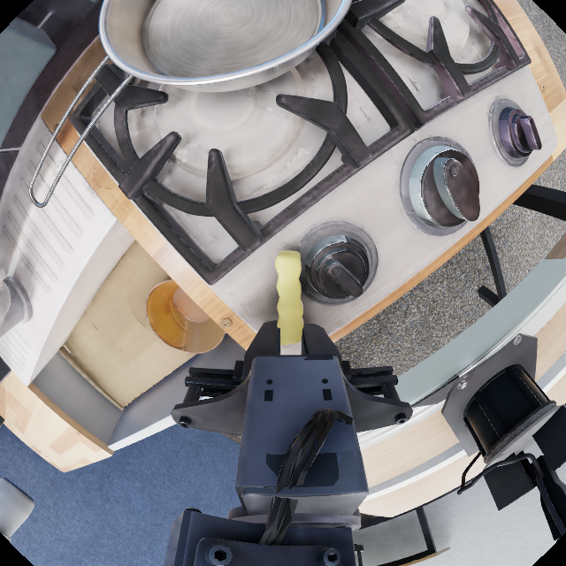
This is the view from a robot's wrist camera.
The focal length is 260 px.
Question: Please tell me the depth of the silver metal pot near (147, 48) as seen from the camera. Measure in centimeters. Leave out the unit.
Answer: 7.3

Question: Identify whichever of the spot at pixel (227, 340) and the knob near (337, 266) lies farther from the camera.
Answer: spot at pixel (227, 340)

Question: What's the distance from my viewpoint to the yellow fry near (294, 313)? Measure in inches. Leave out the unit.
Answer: 5.3

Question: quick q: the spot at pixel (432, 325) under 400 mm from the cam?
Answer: No.

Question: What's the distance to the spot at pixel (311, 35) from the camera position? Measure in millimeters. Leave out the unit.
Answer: 76

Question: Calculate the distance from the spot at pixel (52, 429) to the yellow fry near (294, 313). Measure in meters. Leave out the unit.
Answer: 0.461

